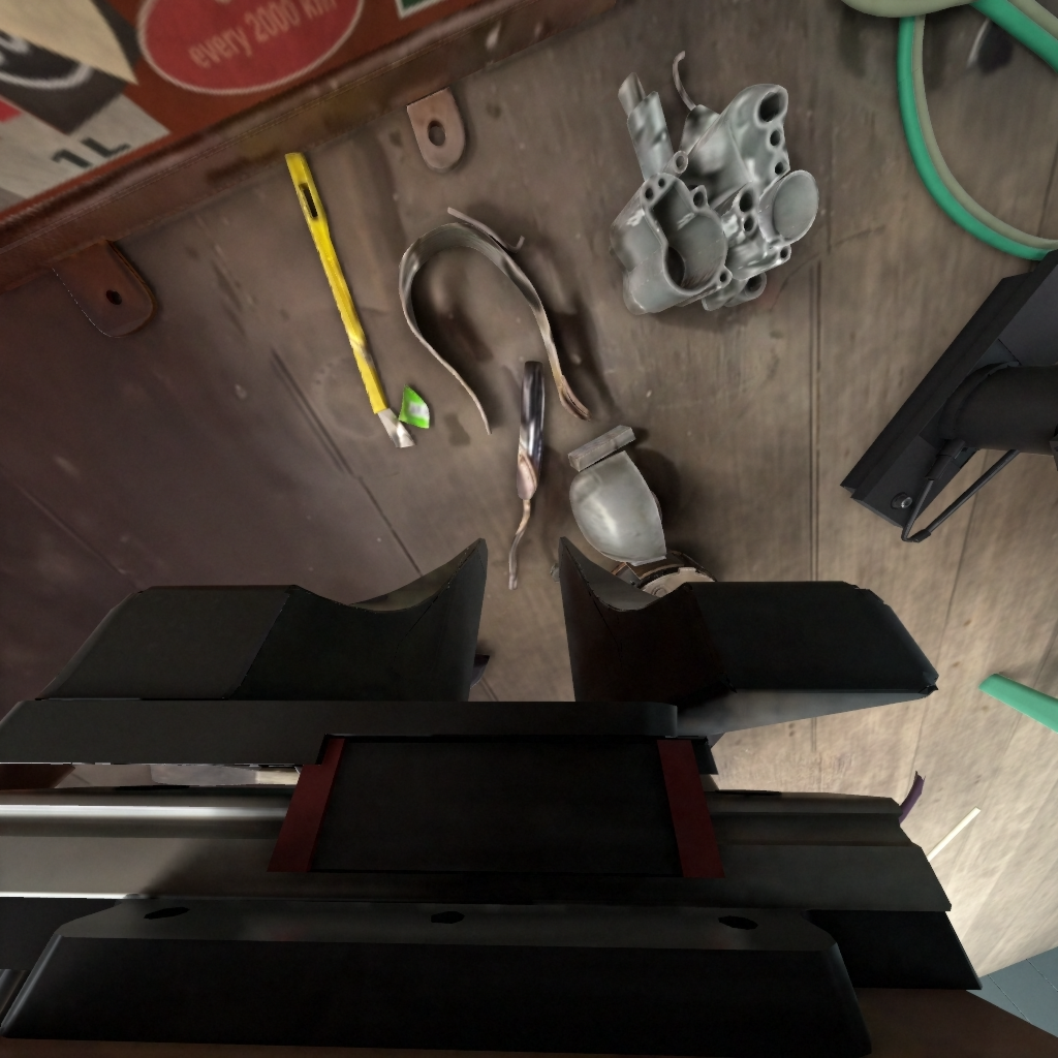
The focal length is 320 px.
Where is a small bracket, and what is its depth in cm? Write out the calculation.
Location: (432, 106)
Endpoints: (416, 140), (463, 124)
Apparent size = √((463 − 416)² + (140 − 124)²) = 50 px
Real size ≈ 2.8 cm
Depth = focal length × real size / apparent size = 320 × 2.8 / 50 = 17.9 cm
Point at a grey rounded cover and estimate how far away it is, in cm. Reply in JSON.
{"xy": [604, 518], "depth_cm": 23.3}
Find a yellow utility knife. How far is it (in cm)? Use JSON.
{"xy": [350, 323], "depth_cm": 20.3}
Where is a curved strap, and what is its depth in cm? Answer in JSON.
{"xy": [422, 251], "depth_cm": 18.7}
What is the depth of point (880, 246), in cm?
23.6
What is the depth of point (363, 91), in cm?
15.8
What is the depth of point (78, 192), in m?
0.148
